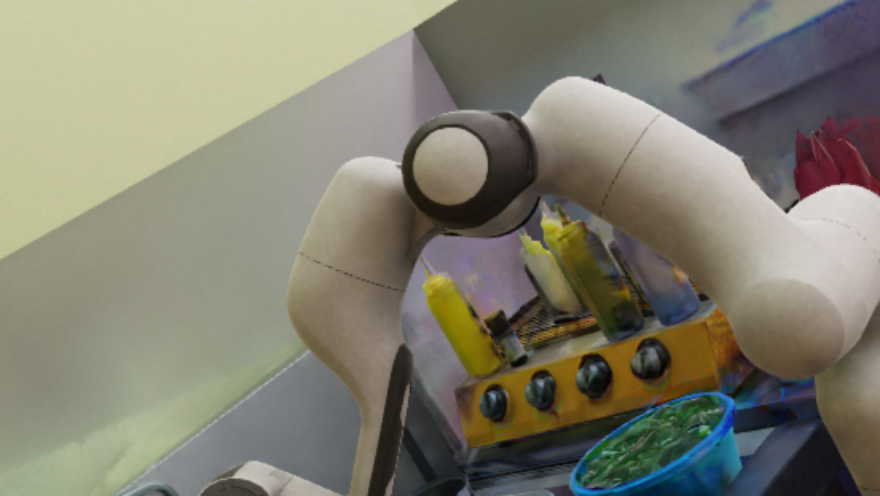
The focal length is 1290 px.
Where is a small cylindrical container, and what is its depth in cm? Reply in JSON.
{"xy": [507, 340], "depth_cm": 205.9}
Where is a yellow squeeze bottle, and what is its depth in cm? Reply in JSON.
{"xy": [482, 354], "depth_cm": 210.4}
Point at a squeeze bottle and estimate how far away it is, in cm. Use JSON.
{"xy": [547, 267], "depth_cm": 208.1}
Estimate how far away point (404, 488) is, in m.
2.163
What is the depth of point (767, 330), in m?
1.052
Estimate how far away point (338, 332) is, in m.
1.206
